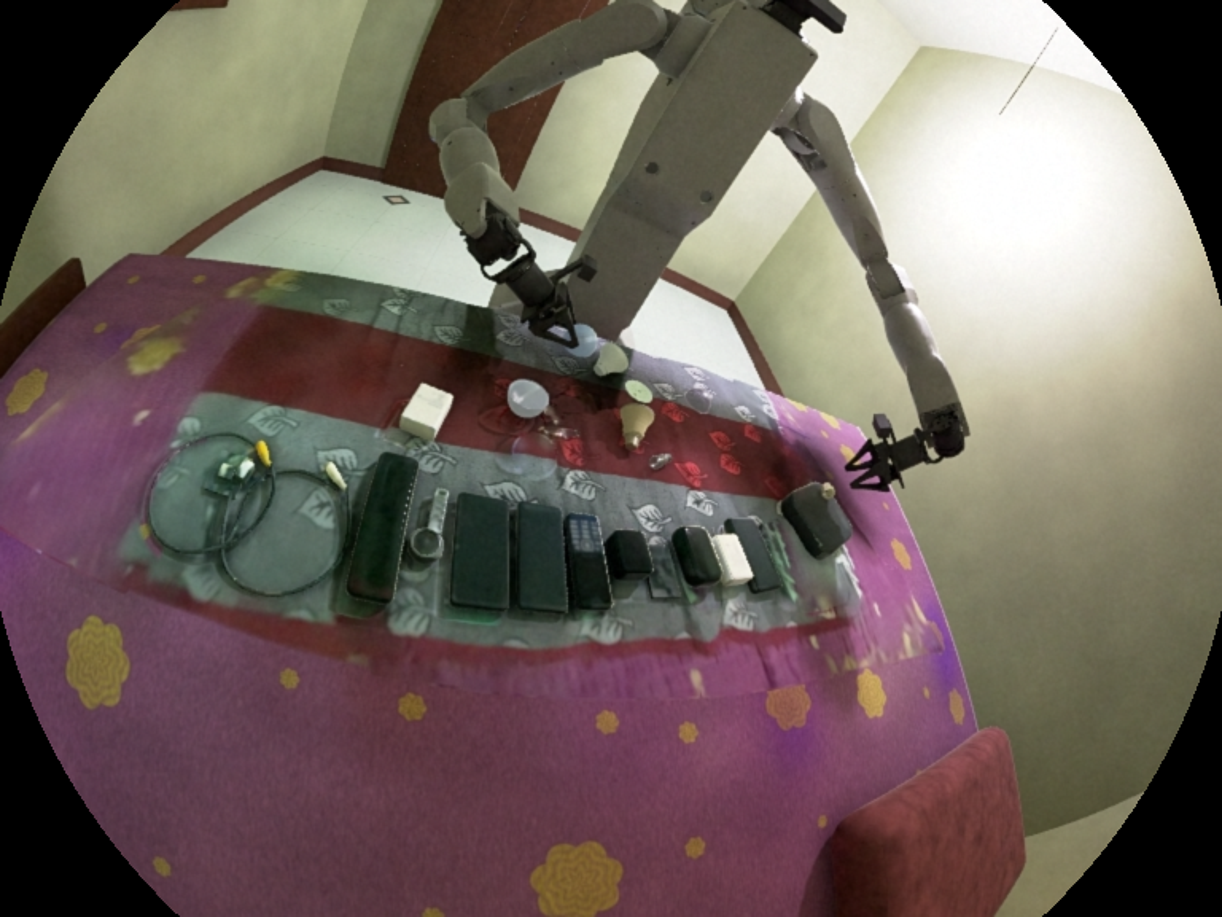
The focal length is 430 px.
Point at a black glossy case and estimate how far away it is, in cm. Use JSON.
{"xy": [707, 572], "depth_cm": 53.9}
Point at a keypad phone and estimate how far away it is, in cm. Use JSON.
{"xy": [589, 548], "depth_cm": 50.4}
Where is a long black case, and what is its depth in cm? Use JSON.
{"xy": [382, 513], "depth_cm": 40.1}
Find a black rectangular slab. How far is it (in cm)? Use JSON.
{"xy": [478, 577], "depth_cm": 41.6}
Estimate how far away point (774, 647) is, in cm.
54.5
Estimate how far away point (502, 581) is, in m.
0.425
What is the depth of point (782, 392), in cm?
239.4
